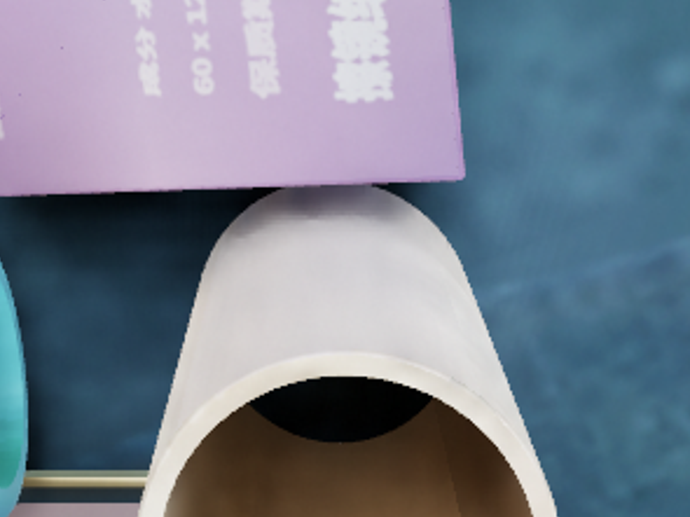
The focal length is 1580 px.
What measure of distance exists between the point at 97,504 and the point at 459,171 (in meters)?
0.084

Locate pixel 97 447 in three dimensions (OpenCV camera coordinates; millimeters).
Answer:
(-41, 32, 266)

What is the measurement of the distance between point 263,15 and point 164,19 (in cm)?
1.3

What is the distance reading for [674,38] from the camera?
0.824ft

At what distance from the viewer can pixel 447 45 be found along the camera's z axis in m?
0.212

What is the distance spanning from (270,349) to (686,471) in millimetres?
122

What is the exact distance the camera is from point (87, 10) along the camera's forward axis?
0.691 feet

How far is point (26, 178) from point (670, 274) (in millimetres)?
107

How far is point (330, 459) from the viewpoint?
0.844 feet

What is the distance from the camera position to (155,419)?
265mm

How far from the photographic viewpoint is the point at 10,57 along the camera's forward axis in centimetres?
21.2

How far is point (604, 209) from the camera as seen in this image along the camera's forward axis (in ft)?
0.844

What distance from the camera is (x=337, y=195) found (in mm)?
242

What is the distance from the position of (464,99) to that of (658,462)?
0.232 feet

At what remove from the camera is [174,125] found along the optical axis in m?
0.214

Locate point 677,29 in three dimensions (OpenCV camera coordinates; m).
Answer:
(0.053, -0.037, 0.251)

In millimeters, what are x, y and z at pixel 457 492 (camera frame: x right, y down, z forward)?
(16, 33, 222)
